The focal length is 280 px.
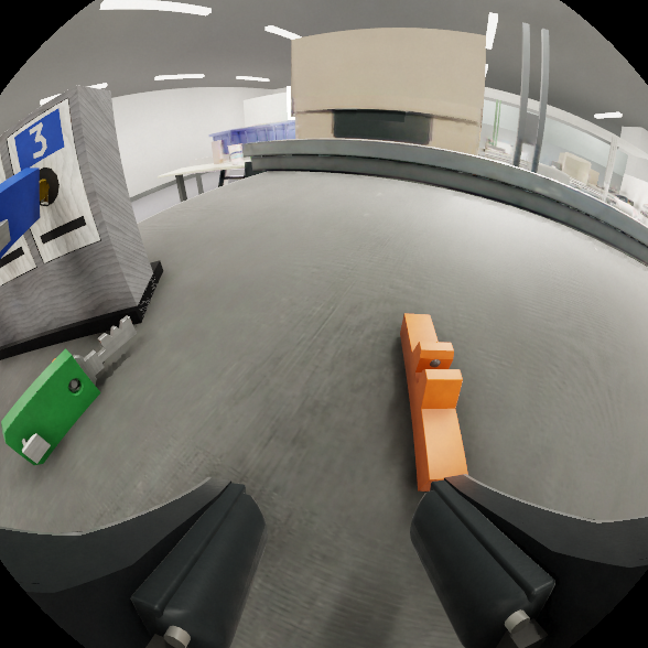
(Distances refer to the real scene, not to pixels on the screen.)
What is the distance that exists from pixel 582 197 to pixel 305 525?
69.0 centimetres

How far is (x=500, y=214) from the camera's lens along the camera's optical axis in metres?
0.396

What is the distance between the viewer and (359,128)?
2.094ft

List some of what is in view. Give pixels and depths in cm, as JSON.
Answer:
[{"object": "blue rectangular block", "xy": [35, 213], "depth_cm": 9.3}, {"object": "key", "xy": [107, 343], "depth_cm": 13.4}]

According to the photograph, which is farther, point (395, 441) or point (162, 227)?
point (162, 227)

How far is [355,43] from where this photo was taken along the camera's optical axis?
46.7 centimetres

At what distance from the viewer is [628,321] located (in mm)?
170

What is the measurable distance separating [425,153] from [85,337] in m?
0.634

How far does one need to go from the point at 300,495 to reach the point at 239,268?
0.195m

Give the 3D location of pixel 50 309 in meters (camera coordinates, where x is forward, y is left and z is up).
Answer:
(0.148, 0.226, 0.013)

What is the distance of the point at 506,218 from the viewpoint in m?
0.378

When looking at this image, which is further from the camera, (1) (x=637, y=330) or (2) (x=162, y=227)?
(2) (x=162, y=227)

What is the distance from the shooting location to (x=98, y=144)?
11.1cm

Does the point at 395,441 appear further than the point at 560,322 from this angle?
No

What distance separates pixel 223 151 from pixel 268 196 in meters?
0.845

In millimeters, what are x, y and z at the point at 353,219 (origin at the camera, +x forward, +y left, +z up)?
(326, -36, 129)

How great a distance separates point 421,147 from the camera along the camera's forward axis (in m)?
0.475

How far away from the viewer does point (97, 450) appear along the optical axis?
0.332 ft
